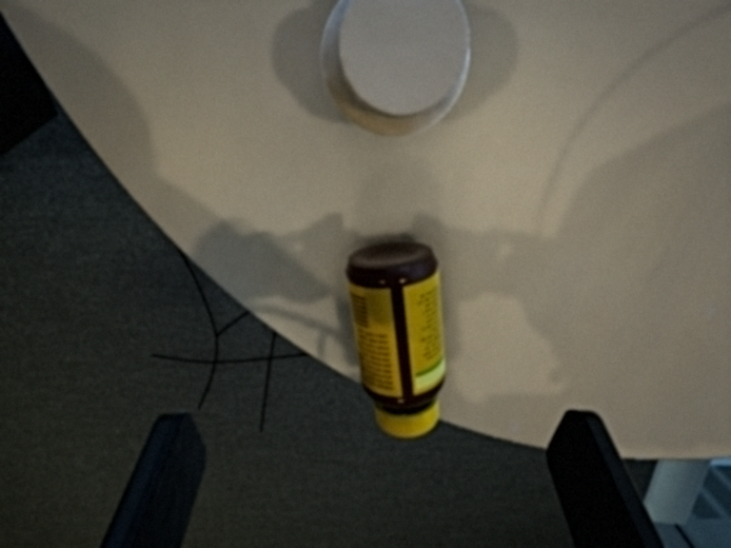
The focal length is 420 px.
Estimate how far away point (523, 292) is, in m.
0.258
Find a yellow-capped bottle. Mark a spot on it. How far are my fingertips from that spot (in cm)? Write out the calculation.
Where the fingertips would meet: at (375, 386), depth ≈ 11.1 cm
Yellow-capped bottle: at (396, 318), depth ≈ 20.8 cm
Forward = object depth - fingertip depth = 20.8 - 11.1 = 9.7 cm
Right of the fingertips ≈ 1.3 cm
Down from the fingertips ≈ -0.8 cm
Distance = sqrt(forward^2 + right^2 + down^2) = sqrt(9.7^2 + 1.3^2 + (-0.8)^2) = 9.8 cm
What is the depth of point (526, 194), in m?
0.237
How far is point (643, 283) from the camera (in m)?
0.257
